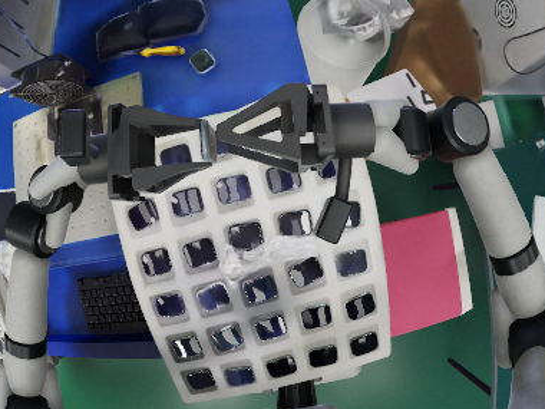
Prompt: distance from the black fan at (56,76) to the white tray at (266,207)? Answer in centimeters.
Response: about 40.1 cm

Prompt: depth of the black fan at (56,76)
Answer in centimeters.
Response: about 41.3 cm

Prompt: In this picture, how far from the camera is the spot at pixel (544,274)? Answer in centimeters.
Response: about 27.8 cm

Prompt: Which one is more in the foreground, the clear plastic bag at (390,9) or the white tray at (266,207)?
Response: the white tray

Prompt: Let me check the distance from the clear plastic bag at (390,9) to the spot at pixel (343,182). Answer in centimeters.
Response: about 65.5 cm

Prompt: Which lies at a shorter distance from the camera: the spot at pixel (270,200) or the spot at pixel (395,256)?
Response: the spot at pixel (270,200)

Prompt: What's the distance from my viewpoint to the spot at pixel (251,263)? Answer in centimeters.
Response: about 46.2 cm

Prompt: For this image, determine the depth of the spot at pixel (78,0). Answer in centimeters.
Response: about 54.6 cm

